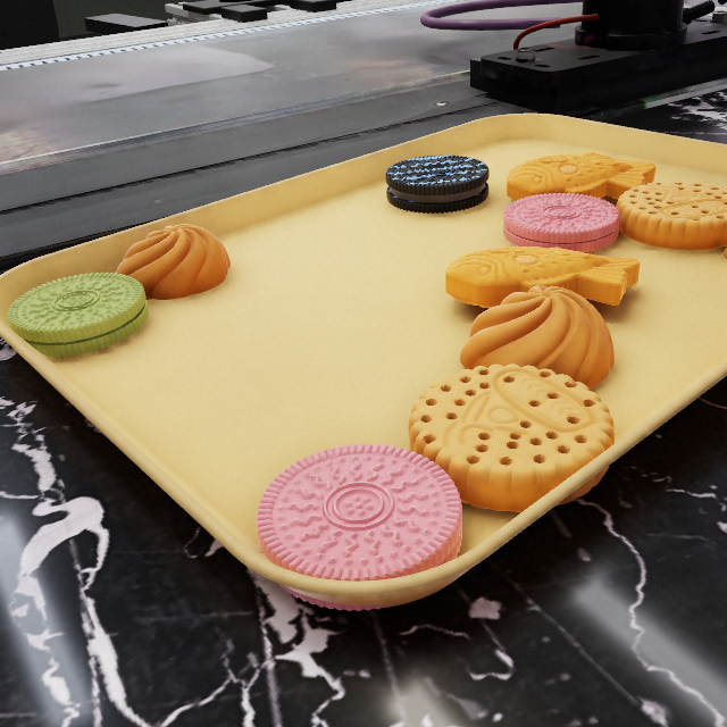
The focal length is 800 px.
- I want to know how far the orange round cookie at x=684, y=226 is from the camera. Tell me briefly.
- 11.5 inches, roughly.
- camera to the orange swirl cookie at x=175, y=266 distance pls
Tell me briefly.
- Looks like 11.4 inches.
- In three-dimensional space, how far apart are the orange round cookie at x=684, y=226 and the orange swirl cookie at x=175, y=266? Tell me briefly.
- They're about 7.3 inches apart.
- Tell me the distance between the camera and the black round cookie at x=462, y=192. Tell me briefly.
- The depth is 13.6 inches.
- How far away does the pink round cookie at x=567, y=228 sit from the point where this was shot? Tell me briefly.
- Roughly 11.8 inches from the viewpoint.
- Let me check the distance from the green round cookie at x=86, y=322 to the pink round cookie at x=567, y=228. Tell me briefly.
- Somewhere around 6.9 inches.
